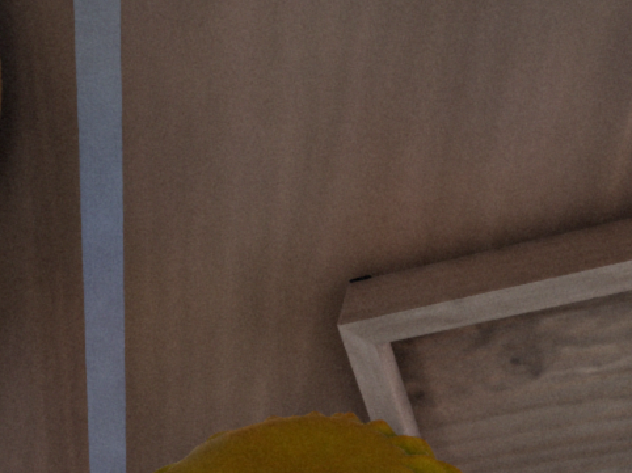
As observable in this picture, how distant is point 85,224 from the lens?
8.85 inches

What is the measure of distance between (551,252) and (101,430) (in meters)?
0.145

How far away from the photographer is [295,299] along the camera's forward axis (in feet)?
0.732

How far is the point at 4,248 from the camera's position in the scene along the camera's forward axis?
0.232 metres

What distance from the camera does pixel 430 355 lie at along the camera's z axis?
0.694ft

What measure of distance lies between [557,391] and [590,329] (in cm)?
2.0

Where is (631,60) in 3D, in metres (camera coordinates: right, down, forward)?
(0.074, -0.041, 0.186)

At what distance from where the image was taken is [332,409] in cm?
23.4

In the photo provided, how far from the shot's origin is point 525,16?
0.187 m

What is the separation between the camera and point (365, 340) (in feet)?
0.639

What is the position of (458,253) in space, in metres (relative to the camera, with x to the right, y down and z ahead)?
(0.038, 0.005, 0.211)

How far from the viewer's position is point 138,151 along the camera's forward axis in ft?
0.704

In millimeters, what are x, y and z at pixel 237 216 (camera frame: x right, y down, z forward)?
(-20, -5, 217)

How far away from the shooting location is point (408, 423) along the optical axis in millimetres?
209
